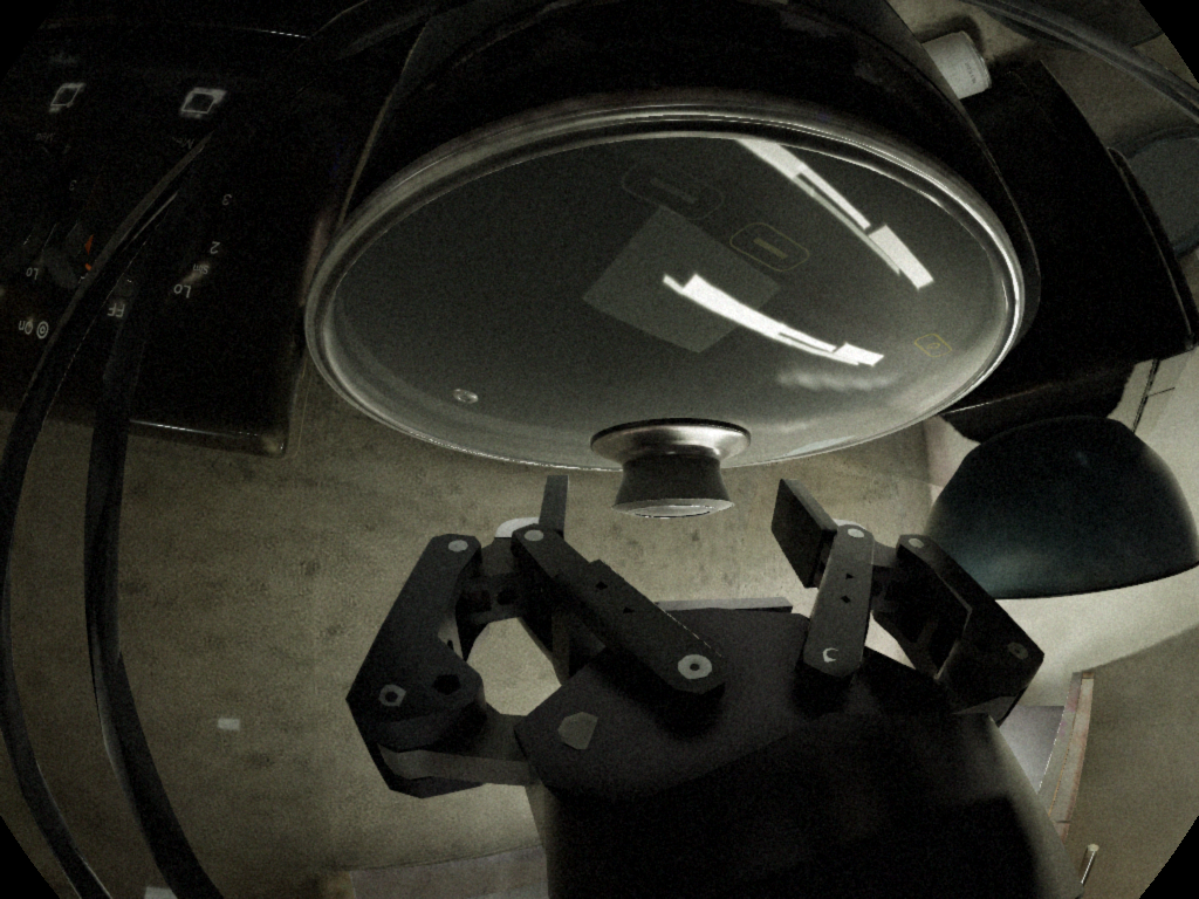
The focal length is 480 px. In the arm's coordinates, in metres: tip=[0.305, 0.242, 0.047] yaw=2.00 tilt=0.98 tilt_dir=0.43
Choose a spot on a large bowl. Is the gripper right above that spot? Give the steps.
Large bowl: at (1067, 515)
Where the gripper would land: (671, 441)
Gap right in the picture ≈ 0.268 m
Gap up in the picture ≈ -0.023 m
Picture right, in the arm's axes = (cos(yaw), sin(yaw)) = (cos(2.00), sin(2.00)) = (-0.416, 0.909)
Picture up, in the arm's axes = (-sin(yaw), cos(yaw)) = (-0.909, -0.416)
Move = gap right × picture right + gap up × picture up = 0.268 × (-0.416, 0.909) + (-0.023) × (-0.909, -0.416) = (-0.091, 0.253) m
Goal = tip + move = (0.305, 0.242) + (-0.091, 0.253) = (0.214, 0.495) m
Length of the move = √((-0.091)² + 0.253²) = 0.269 m
Lined up (within 0.02 m)? 0.269 ≥ 0.02, so no
